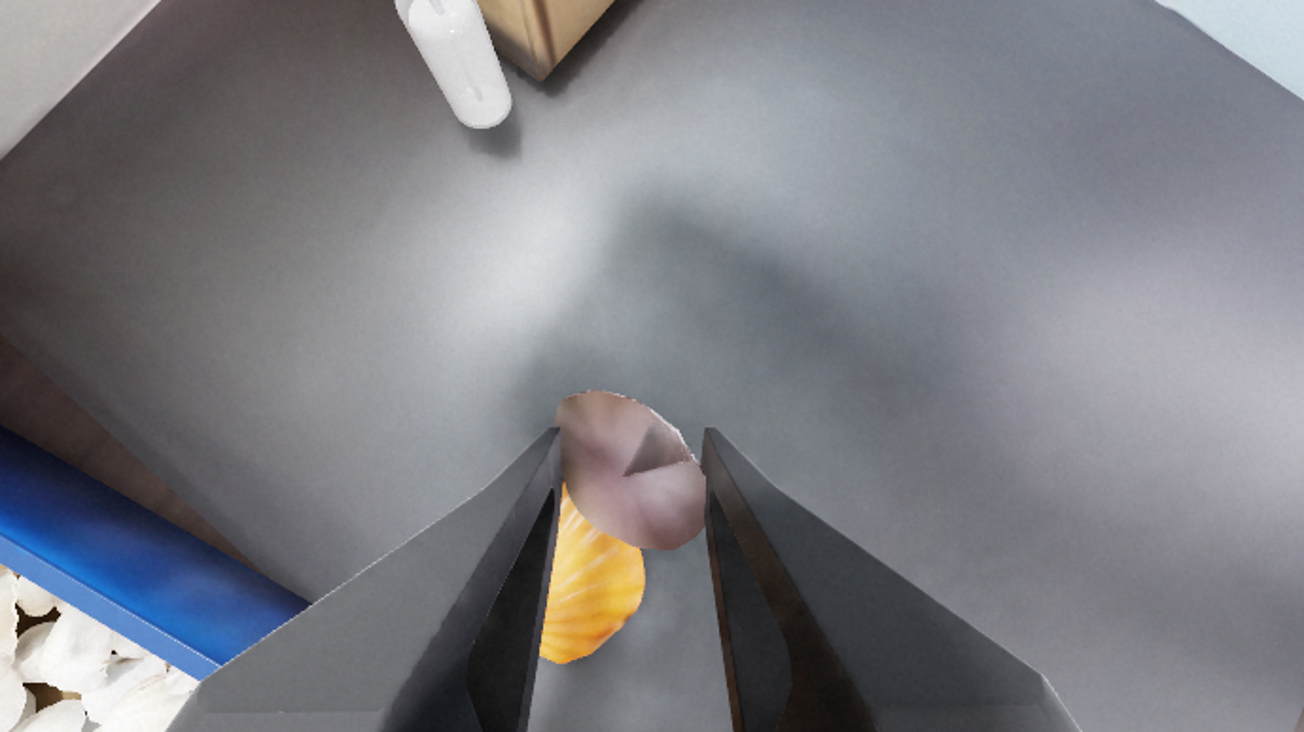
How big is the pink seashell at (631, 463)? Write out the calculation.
Real size ≈ 3.9 cm
Opposite edges: (621, 395), (645, 548)
Size in the image = sqrt((645 - 621)^2 + (548 - 395)^2) = 155 px
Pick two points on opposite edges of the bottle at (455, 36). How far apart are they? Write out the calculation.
Real size ≈ 2.3 cm
Opposite edges: (418, 50), (485, 26)
Size in the image = sqrt((485 - 418)^2 + (50 - 26)^2) = 71 px
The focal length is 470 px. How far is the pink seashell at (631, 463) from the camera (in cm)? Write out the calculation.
Depth = focal length * real size / size in the image = 470 * 3.9 / 155 = 11.8 cm
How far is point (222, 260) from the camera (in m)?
0.181
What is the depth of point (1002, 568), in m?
0.176
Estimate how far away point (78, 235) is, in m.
0.180
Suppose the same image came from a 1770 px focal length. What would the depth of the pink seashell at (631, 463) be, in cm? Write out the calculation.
Depth = focal length * real size / size in the image = 1770 * 3.9 / 155 = 44.5 cm
